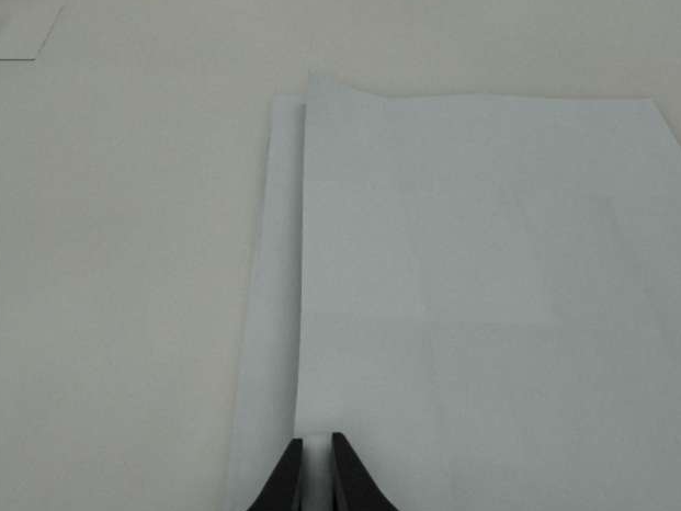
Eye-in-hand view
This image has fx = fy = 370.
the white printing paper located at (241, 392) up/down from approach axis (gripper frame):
1.0cm down
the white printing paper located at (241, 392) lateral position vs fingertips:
3.1cm left
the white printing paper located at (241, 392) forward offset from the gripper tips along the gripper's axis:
4.4cm
